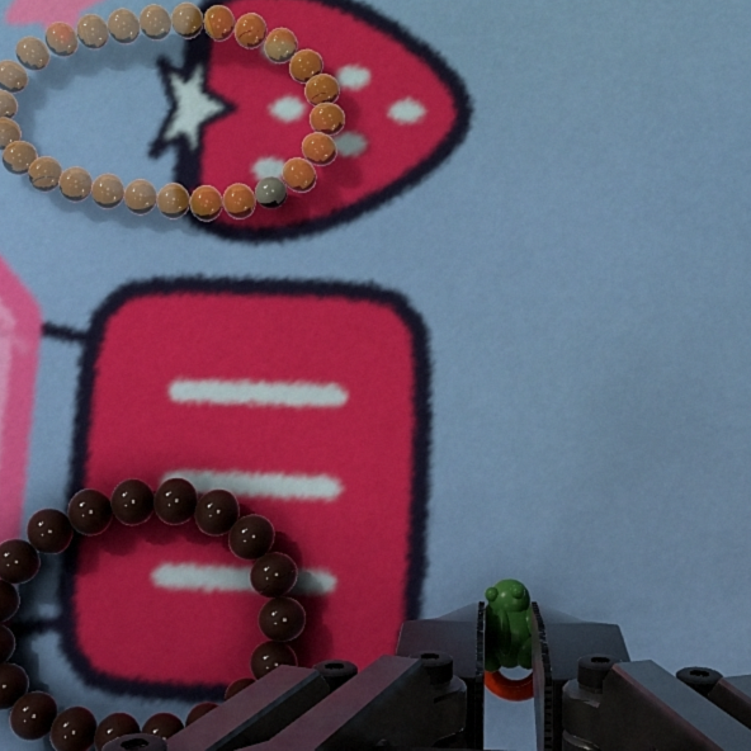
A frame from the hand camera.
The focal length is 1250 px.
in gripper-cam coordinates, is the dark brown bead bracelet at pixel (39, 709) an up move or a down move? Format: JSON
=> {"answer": "down"}
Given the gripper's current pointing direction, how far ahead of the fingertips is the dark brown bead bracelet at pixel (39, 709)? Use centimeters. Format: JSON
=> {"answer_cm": 1.2}
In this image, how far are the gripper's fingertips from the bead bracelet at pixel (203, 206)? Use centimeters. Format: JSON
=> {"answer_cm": 11.4}
